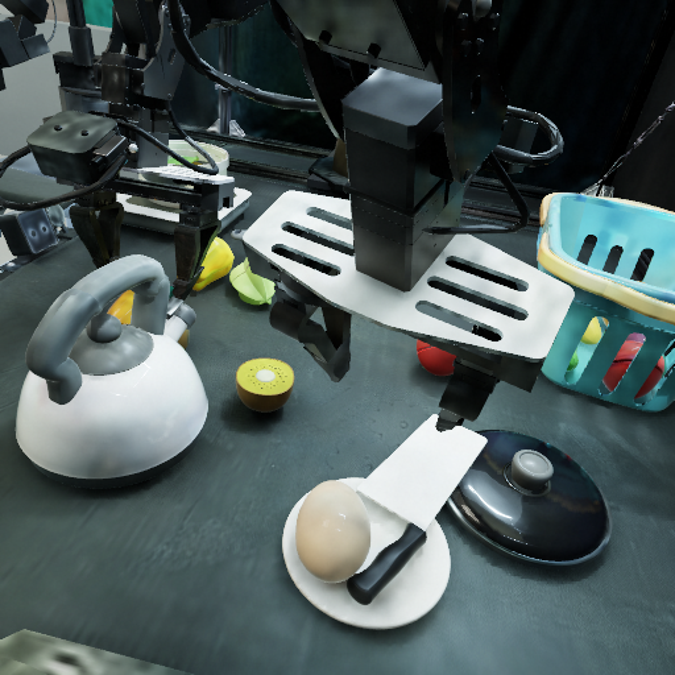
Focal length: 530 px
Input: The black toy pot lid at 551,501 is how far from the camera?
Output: The scene depth at the black toy pot lid at 551,501 is 35.3 cm.
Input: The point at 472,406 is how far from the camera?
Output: The scene depth at the point at 472,406 is 23.7 cm.
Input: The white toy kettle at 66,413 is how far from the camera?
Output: The scene depth at the white toy kettle at 66,413 is 31.7 cm.
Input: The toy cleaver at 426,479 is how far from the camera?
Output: The scene depth at the toy cleaver at 426,479 is 35.8 cm.
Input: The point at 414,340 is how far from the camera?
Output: The scene depth at the point at 414,340 is 53.5 cm.
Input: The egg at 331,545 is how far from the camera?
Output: The scene depth at the egg at 331,545 is 27.7 cm.
